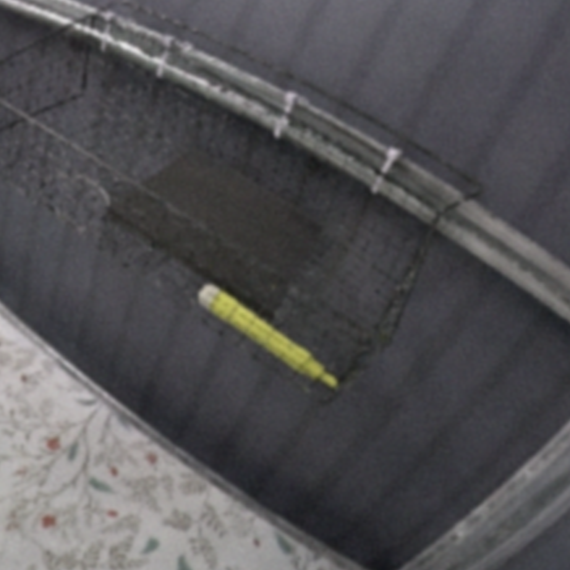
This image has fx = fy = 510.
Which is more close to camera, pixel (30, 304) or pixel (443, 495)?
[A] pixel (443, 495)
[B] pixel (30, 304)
A
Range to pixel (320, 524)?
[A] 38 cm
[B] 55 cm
B
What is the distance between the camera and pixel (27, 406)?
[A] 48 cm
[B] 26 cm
A
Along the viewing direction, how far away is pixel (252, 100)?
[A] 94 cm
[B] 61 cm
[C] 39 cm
C
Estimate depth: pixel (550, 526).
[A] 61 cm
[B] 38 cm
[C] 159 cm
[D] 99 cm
B
